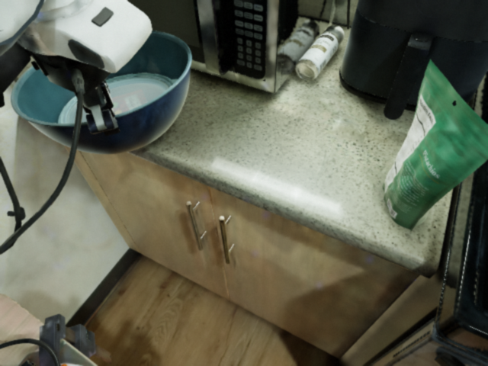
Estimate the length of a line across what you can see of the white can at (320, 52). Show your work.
Physical span ≈ 5.0 cm
Endpoints: (311, 45), (329, 59)
Span in the image = √((329 - 311)² + (59 - 45)²) = 23 px
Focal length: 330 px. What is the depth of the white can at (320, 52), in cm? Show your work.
Depth = focal length × physical span / span in the image = 330 × 5.0 / 23 = 71.7 cm
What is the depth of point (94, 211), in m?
1.090
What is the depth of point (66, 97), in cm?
64.2
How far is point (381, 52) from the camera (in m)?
0.605
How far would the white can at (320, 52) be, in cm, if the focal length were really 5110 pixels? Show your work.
Depth = focal length × physical span / span in the image = 5110 × 5.0 / 23 = 1110.9 cm
